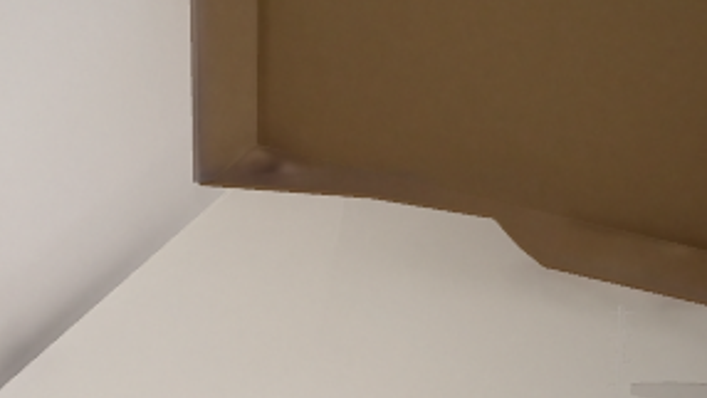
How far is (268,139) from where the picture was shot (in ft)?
2.824

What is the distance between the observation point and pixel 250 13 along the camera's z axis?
83.2cm

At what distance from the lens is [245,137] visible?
0.854 metres

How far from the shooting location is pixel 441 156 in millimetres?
822

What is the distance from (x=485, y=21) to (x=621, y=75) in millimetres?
61

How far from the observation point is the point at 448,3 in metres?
0.792

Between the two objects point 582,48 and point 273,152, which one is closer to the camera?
point 582,48

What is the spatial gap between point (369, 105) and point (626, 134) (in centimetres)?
11.7

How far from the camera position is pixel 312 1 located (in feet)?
2.697

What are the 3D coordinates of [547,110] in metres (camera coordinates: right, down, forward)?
(0.080, -0.037, 0.790)

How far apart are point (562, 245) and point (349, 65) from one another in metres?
0.125

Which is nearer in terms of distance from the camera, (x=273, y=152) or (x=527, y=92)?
(x=527, y=92)

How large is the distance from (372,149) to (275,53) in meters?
0.061

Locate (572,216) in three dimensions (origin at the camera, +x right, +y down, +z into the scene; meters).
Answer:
(0.092, 0.007, 0.803)

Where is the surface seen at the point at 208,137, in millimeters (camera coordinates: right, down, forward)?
(-63, -27, 822)

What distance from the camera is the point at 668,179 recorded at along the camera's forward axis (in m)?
0.776

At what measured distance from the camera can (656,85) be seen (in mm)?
763

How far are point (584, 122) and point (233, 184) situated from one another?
0.158m

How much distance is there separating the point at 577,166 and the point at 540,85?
0.038 m

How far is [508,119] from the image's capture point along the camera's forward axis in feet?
2.624

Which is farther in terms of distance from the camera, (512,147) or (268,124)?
(268,124)
